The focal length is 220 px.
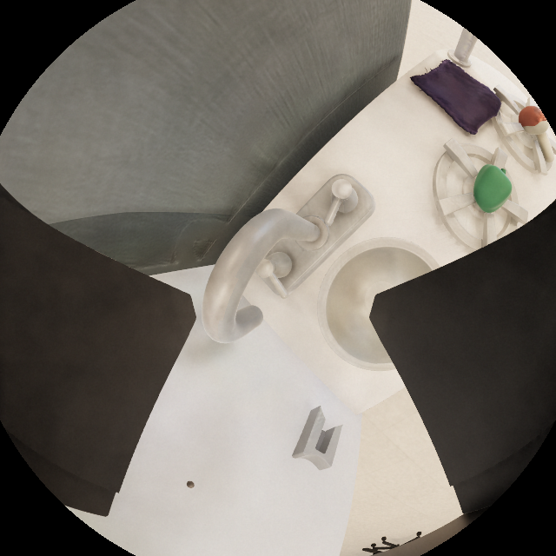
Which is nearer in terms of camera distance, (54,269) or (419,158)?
(54,269)

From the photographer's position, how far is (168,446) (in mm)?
91

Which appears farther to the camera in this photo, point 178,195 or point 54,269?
point 178,195

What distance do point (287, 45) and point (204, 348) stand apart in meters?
0.282

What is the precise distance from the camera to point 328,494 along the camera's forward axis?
4.79 inches

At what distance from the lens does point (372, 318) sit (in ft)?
0.257

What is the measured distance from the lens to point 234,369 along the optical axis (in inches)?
7.12

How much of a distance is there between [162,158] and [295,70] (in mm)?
157

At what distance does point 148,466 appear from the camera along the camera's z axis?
7.2cm

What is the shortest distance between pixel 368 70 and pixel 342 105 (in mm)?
79

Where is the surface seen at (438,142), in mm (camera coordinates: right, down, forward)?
(189, -160, 168)

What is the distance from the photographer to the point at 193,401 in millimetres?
129

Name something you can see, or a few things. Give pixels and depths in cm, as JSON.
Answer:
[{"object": "dark purple cloth", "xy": [419, 81], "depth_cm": 14.7}, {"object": "spout", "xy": [239, 321], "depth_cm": 13.9}, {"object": "tap handle", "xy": [273, 267], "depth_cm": 19.7}]

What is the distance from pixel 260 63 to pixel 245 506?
332 millimetres

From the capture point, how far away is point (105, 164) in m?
0.102

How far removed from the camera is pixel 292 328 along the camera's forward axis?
0.870ft

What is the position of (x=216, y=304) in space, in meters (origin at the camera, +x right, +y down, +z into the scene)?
(-0.029, 0.013, 0.100)

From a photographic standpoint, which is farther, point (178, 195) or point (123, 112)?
point (178, 195)
